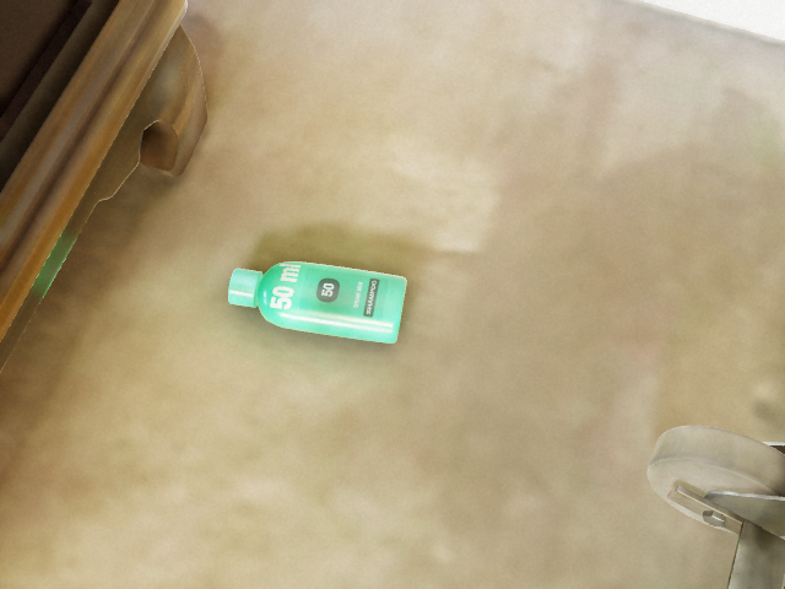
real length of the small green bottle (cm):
10
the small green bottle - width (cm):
4
